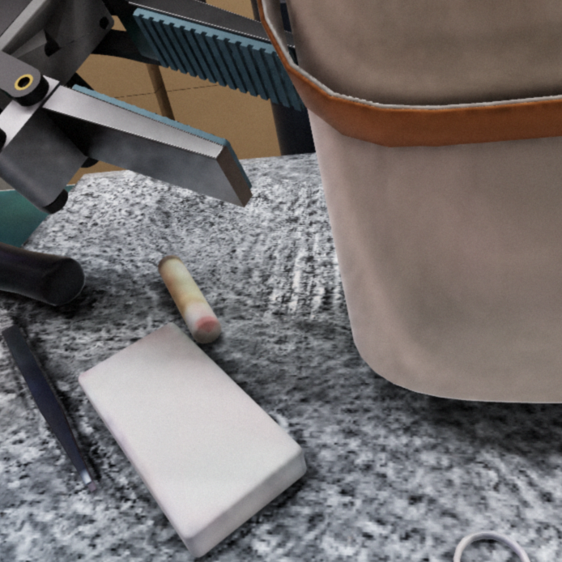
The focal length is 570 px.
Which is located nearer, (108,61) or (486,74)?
(486,74)

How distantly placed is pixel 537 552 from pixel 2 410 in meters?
0.202

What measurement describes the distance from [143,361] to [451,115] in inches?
6.17

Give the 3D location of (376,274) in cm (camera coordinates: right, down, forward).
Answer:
(2.6, -0.2, 15.3)

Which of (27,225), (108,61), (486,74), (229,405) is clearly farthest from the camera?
(108,61)

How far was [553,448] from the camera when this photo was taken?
177mm

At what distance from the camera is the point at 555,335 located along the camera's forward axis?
5.72 inches

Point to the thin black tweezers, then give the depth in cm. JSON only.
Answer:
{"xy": [57, 412], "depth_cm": 21.9}

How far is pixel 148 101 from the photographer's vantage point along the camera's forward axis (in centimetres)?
190.1

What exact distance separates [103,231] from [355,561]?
0.251 m

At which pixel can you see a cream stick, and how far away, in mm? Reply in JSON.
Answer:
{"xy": [176, 284], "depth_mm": 262}

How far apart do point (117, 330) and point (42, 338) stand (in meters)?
0.037

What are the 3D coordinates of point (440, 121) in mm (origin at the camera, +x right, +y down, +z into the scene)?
(31, -31, 110)

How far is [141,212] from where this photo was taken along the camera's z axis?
0.357 meters

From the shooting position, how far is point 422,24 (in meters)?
0.107

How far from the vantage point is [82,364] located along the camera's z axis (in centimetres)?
24.9

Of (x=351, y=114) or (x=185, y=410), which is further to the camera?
(x=185, y=410)

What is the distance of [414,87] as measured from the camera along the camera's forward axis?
0.115 m

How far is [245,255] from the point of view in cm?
29.6
